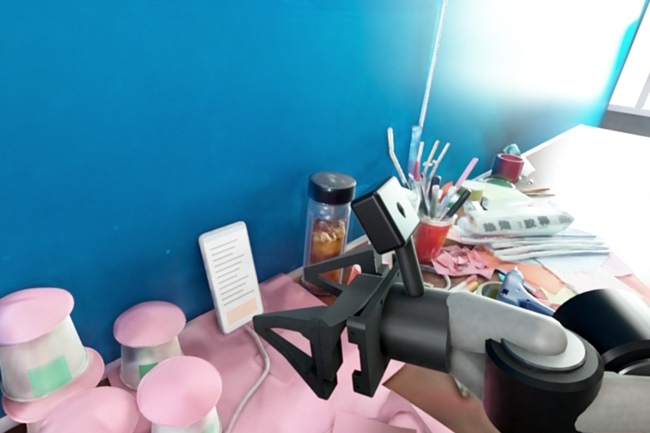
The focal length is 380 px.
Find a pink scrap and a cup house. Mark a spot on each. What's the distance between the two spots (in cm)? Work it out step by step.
Pink scrap: pixel (356, 432), depth ≈ 40.6 cm
Cup house: pixel (46, 337), depth ≈ 33.3 cm
Difference in the image plane ≈ 30.3 cm
Depth difference = 40.6 − 33.3 = 7.3 cm
Straight-line distance = √(difference in the image plane² + depth difference²) = √(30.3² + 7.3²) = 31.2 cm
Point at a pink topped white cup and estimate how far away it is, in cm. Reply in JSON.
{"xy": [193, 423], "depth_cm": 33.6}
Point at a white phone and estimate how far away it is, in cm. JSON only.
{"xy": [228, 269], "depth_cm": 52.3}
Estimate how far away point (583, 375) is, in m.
0.196
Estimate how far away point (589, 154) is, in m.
1.599
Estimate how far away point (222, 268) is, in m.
0.516
